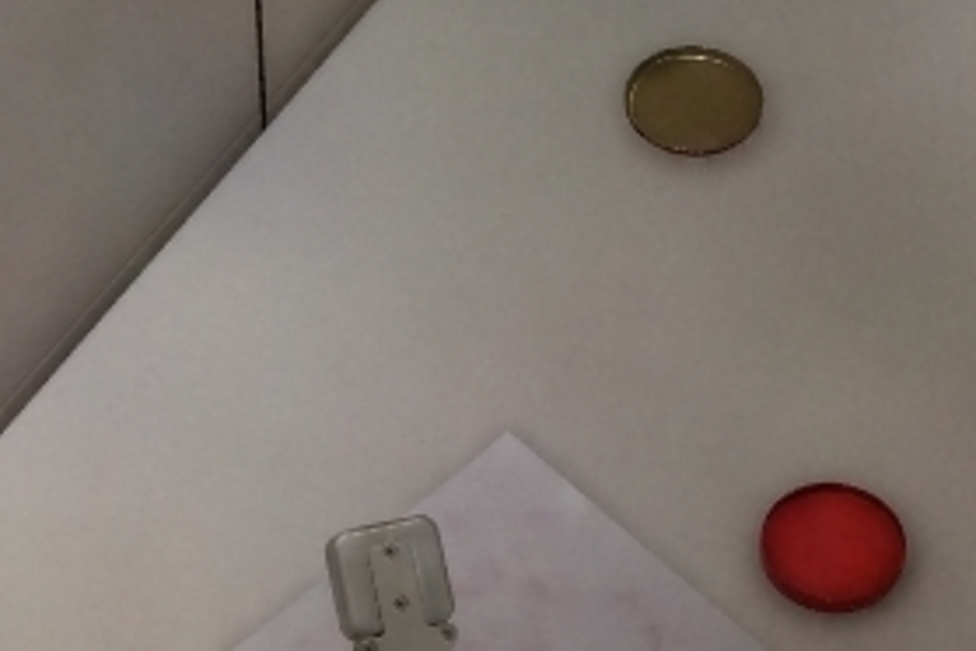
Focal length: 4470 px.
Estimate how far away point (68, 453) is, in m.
2.000
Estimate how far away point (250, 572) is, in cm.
195.5
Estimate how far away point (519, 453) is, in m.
1.990
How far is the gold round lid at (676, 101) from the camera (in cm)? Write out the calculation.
Physical size ≈ 6.6 cm
Edge pixels: (622, 101), (761, 101)
Size in pixels = 761 - 622 = 139 px
Distance from the camera = focal length · physical size / size in pixels = 4470 · 6.6 / 139 = 212.2 cm
